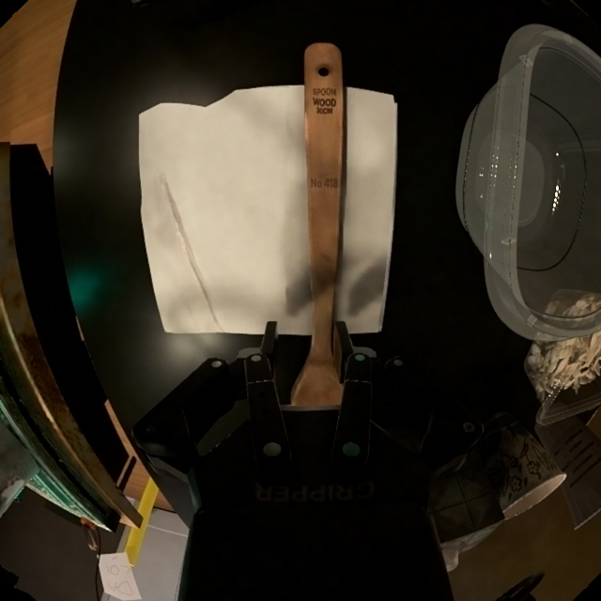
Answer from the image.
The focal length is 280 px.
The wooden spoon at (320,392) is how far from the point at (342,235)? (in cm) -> 12.3 cm
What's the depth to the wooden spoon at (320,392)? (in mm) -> 216 mm
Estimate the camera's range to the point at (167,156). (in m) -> 0.148 m
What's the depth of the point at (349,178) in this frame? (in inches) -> 6.1 in
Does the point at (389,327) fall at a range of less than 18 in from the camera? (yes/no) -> Yes
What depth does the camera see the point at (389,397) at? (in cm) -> 12.9 cm
